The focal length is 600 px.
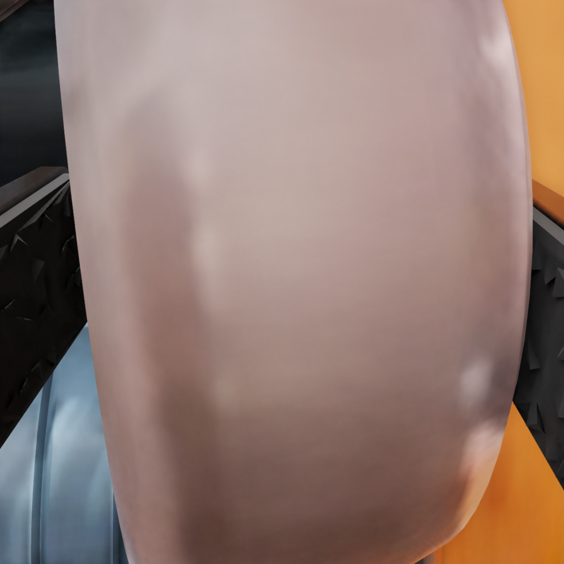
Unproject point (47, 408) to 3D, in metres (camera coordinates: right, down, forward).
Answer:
(-0.056, 0.030, 0.143)

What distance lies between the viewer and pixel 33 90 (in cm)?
16.3

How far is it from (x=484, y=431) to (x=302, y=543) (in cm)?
2.2

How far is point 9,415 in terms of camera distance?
0.217 ft

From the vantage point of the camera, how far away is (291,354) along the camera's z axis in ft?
0.17

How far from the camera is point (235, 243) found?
48 mm

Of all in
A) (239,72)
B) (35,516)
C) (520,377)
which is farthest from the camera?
(35,516)

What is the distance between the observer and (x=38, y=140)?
0.539 ft

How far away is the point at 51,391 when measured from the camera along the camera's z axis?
0.15 metres

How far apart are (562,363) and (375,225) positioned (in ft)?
0.08

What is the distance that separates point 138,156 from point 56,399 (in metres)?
0.11

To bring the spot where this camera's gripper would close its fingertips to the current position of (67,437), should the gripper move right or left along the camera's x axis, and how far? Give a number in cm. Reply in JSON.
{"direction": "left", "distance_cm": 4.9}

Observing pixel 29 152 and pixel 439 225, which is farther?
pixel 29 152

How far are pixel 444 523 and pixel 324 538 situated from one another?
1.7cm

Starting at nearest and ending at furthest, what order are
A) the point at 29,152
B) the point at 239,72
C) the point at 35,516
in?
the point at 239,72 → the point at 35,516 → the point at 29,152

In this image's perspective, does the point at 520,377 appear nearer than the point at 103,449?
Yes

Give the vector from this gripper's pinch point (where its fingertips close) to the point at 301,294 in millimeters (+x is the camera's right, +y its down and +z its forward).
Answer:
(2, 7, -43)

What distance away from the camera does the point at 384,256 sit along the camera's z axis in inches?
2.02

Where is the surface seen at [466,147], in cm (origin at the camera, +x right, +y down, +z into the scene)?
(1.6, -1.2, 5.3)

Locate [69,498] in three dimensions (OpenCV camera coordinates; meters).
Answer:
(-0.047, 0.048, 0.133)

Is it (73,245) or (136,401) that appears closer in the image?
(136,401)

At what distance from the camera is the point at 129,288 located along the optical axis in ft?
0.16

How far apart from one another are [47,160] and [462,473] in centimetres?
14.3

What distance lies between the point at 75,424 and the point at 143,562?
3.30 inches

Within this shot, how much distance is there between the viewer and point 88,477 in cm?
13.5

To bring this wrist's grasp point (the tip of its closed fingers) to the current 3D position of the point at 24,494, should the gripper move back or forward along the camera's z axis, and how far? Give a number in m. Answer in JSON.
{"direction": "forward", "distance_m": 0.039}

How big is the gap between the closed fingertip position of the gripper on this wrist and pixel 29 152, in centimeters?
10.3
